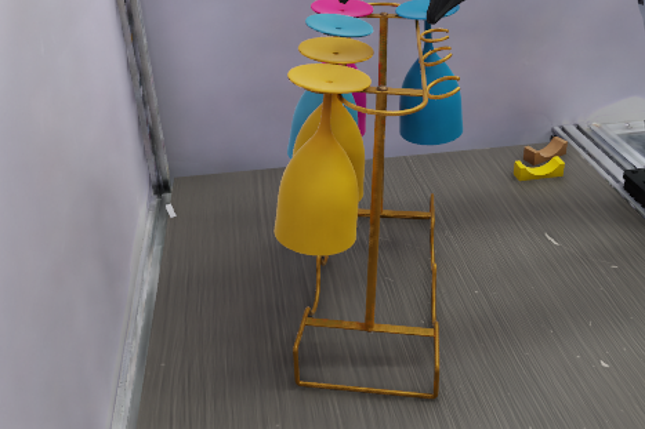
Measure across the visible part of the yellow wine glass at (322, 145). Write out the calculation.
Real span ≈ 18.2 cm
Opposite edges: (313, 255), (330, 63)
Span in pixels = √((330 − 313)² + (255 − 63)²) = 193 px
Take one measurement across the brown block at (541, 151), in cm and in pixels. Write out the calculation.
Real span ≈ 8.3 cm
Opposite edges: (523, 158), (567, 143)
Span in pixels = √((567 − 523)² + (158 − 143)²) = 46 px
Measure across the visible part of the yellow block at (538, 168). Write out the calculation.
Real span ≈ 8.2 cm
Opposite edges: (513, 172), (564, 165)
Span in pixels = √((564 − 513)² + (172 − 165)²) = 51 px
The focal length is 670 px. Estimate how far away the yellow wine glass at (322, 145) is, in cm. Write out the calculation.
Depth = focal length × real span ÷ span in pixels = 670 × 18.2 ÷ 193 = 63.2 cm
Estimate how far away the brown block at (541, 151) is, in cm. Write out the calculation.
Depth = focal length × real span ÷ span in pixels = 670 × 8.3 ÷ 46 = 120.9 cm
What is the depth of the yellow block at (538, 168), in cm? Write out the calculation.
Depth = focal length × real span ÷ span in pixels = 670 × 8.2 ÷ 51 = 107.7 cm
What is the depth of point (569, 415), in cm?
68.4
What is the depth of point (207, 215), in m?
1.041
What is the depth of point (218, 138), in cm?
117.4
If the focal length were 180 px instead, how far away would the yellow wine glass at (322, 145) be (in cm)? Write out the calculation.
Depth = focal length × real span ÷ span in pixels = 180 × 18.2 ÷ 193 = 17.0 cm
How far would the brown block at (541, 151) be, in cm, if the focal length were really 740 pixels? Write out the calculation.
Depth = focal length × real span ÷ span in pixels = 740 × 8.3 ÷ 46 = 133.5 cm
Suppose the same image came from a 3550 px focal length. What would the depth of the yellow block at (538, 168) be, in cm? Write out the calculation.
Depth = focal length × real span ÷ span in pixels = 3550 × 8.2 ÷ 51 = 570.8 cm
